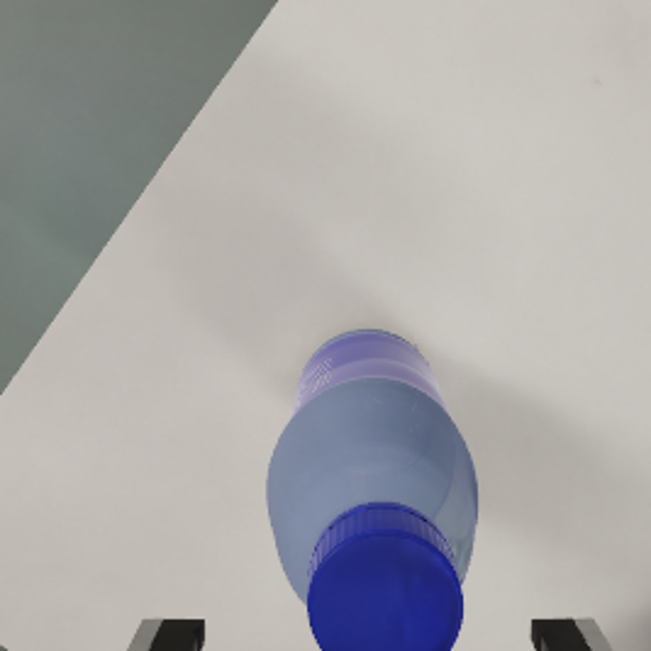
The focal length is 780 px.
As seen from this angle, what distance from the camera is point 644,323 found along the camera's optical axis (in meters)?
0.41

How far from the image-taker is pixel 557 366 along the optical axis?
0.41 metres

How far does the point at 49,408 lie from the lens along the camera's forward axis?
1.396 ft

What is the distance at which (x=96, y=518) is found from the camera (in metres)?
0.43

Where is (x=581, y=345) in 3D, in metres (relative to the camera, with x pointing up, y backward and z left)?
(-0.007, -0.411, -0.135)

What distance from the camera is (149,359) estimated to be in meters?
0.42

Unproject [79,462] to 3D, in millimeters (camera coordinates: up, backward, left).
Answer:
(-67, -430, 129)

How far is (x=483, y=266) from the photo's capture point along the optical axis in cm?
40.6

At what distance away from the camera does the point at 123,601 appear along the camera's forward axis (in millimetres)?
441

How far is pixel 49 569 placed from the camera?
44.0 cm

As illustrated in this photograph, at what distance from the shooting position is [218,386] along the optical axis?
16.57 inches
